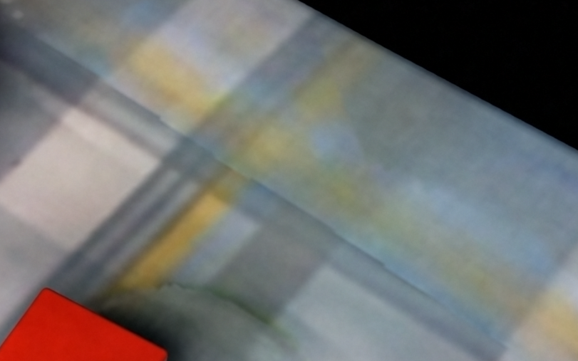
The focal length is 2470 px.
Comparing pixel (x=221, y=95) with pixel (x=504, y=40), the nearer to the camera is pixel (x=221, y=95).
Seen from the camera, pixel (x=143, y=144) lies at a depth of 0.45 m.
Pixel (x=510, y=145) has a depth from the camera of 0.46 m.
